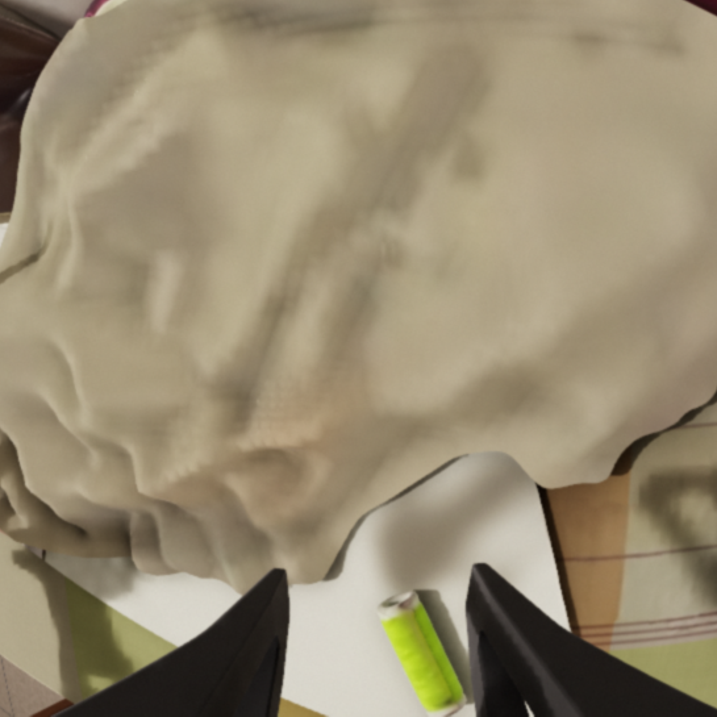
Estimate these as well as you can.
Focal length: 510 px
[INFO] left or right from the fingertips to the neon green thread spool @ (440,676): right
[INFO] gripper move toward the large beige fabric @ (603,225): right 8 cm, up 7 cm, forward 10 cm
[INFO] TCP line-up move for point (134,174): left 13 cm, up 10 cm
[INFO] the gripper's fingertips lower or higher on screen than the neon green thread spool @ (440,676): higher
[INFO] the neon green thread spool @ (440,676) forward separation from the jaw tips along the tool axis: 6 cm
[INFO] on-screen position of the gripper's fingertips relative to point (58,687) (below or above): above
